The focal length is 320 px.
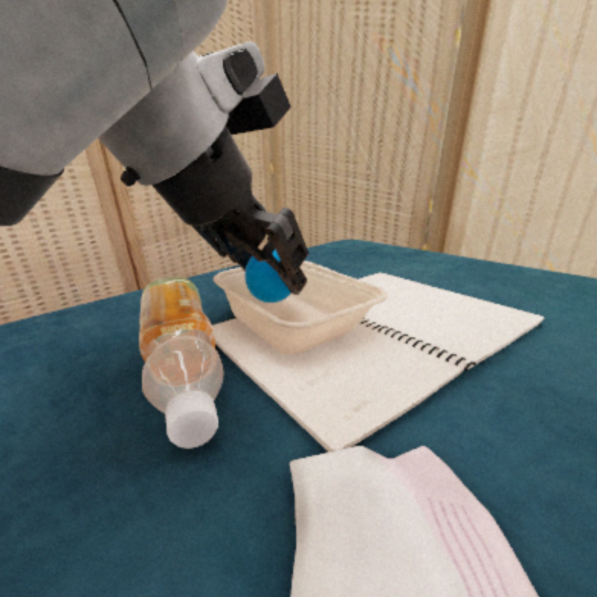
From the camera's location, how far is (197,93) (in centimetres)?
21.0

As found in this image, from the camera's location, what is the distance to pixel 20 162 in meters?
0.112

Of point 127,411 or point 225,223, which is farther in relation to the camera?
point 225,223

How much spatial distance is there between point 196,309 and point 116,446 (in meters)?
0.122

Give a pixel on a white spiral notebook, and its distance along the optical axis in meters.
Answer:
(405, 367), 0.275 meters

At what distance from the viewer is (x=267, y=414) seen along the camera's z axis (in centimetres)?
23.2

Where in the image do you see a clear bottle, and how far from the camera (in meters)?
[170,361], 0.206 meters

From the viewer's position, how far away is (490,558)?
0.128 m

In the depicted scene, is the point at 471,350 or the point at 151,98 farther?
the point at 471,350

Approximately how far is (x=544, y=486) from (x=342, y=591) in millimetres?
137

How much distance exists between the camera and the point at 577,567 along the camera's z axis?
0.473ft

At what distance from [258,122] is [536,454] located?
0.302 metres

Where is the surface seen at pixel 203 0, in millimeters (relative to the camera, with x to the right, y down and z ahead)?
(-37, -112, 128)

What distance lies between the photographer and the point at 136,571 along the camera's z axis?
0.438 ft

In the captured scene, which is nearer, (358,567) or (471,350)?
(358,567)

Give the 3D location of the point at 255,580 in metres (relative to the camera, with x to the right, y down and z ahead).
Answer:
(-0.020, 0.128, 0.133)

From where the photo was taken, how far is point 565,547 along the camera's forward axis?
0.152 m

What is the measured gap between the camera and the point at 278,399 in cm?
23.7

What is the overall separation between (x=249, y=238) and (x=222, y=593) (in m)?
0.248
